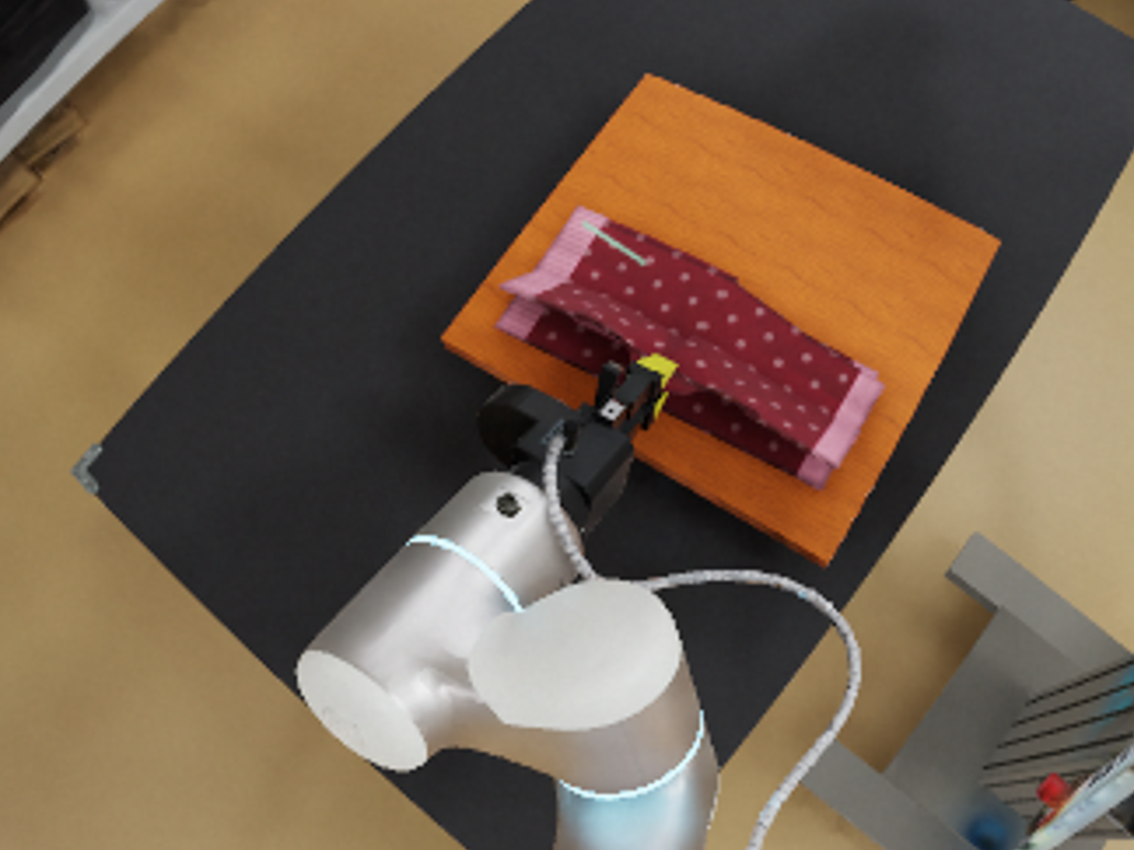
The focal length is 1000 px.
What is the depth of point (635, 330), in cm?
82.2
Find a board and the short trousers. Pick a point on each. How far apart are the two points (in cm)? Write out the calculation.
Board: at (736, 204), depth ≈ 88.6 cm
Short trousers: at (778, 390), depth ≈ 80.6 cm
Offset across the image ≈ 18.3 cm
Depth offset = 88.6 − 80.6 = 8.0 cm
Distance = √(offset across the image² + depth offset²) = √(18.3² + 8.0²) = 20.0 cm
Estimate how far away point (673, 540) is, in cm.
87.3
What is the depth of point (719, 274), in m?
0.85
